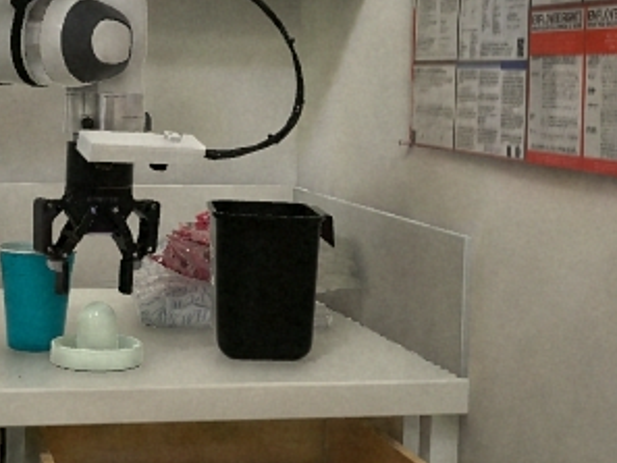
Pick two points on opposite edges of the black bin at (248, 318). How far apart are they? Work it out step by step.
Physical size ~ 12.3 cm
Edge pixels: (209, 280), (317, 280)
Size in the image = 317 - 209 = 108 px
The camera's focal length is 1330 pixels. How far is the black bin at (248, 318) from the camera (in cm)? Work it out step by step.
Distance from the camera = focal length * physical size / size in the image = 1330 * 12.3 / 108 = 151.5 cm
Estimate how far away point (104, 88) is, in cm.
141.3
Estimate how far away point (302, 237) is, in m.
1.467
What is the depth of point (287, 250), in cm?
146.7
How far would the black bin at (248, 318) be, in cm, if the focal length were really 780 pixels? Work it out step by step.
Distance from the camera = focal length * physical size / size in the image = 780 * 12.3 / 108 = 88.8 cm
